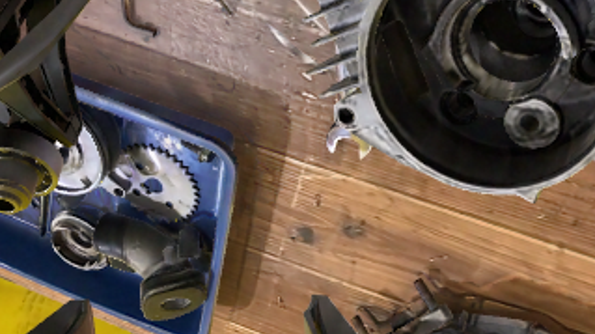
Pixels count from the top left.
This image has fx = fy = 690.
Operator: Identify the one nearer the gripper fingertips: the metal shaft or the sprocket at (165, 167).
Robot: the metal shaft
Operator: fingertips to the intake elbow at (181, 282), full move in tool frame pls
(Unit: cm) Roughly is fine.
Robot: left by 4cm; down by 20cm; forward by 28cm
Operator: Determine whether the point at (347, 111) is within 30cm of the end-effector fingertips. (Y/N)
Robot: Y
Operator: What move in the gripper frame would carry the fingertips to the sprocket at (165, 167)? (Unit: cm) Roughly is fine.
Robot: left by 6cm; down by 14cm; forward by 32cm
